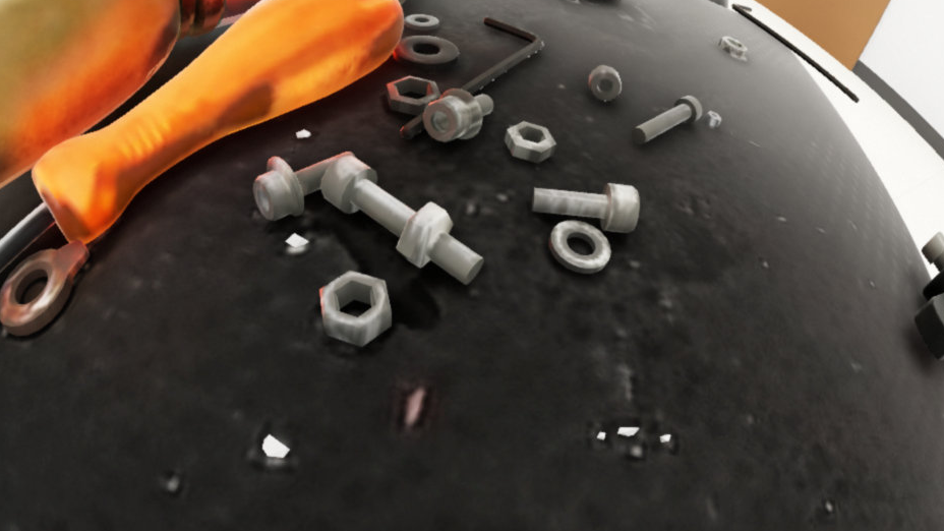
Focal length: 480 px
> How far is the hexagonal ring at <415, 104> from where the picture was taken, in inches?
4.2 inches
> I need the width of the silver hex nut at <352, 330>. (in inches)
0.4 inches
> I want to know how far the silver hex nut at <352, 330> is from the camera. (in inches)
2.7 inches
